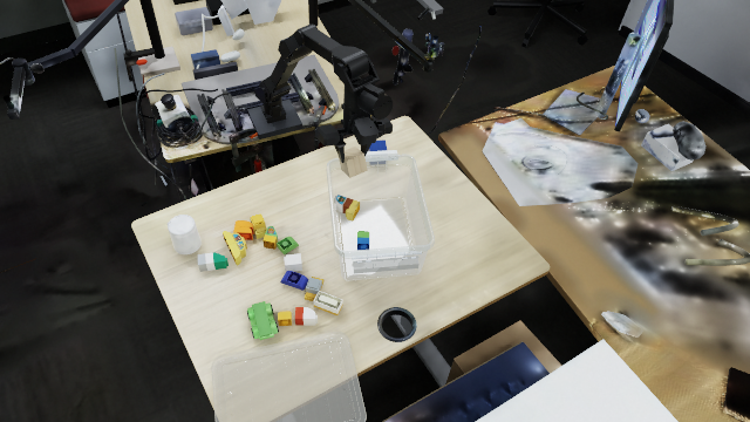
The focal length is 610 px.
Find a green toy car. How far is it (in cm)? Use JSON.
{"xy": [261, 324], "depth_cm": 143.4}
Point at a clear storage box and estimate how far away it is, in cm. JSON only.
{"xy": [410, 230], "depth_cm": 166.1}
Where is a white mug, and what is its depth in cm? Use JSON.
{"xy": [186, 225], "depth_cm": 154.1}
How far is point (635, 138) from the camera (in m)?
2.103
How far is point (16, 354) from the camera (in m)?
2.279
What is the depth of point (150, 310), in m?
2.427
